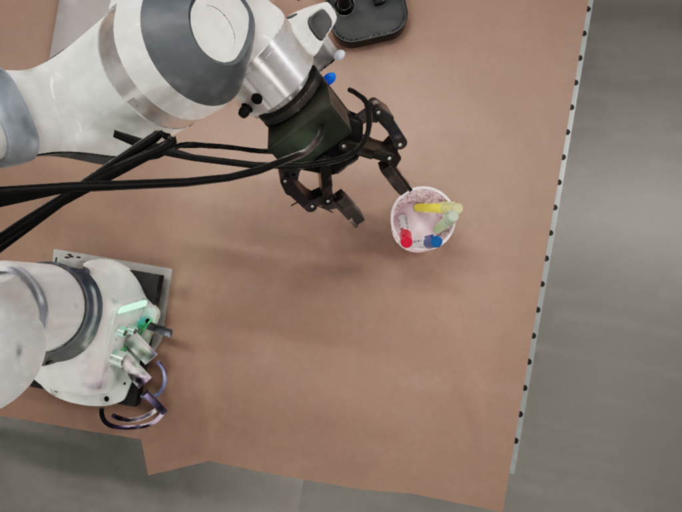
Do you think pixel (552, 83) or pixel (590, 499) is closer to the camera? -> Pixel (552, 83).
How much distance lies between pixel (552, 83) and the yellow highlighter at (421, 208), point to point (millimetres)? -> ~289 millimeters.
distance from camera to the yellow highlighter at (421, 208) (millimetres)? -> ~734 millimeters.
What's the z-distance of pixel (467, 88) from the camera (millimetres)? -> ~776 millimeters.
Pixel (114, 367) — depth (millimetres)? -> ~729 millimeters.
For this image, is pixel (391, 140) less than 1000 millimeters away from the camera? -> Yep.
